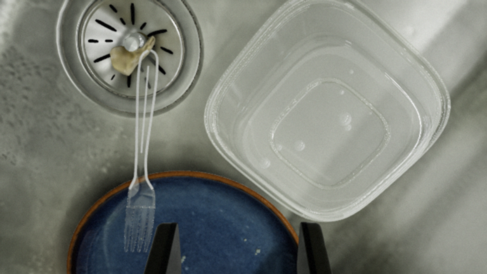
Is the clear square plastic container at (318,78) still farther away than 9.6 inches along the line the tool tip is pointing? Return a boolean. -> False
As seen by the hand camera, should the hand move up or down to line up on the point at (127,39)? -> up
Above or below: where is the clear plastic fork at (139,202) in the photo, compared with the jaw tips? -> Above
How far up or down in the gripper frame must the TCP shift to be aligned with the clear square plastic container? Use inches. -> 0.3 up
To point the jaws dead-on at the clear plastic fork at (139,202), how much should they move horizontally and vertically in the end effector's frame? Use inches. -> 3.3 left, 4.0 down
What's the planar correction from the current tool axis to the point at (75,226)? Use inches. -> 6.2 left, 5.9 down
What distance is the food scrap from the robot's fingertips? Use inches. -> 10.2
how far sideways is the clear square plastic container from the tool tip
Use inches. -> 2.0 right
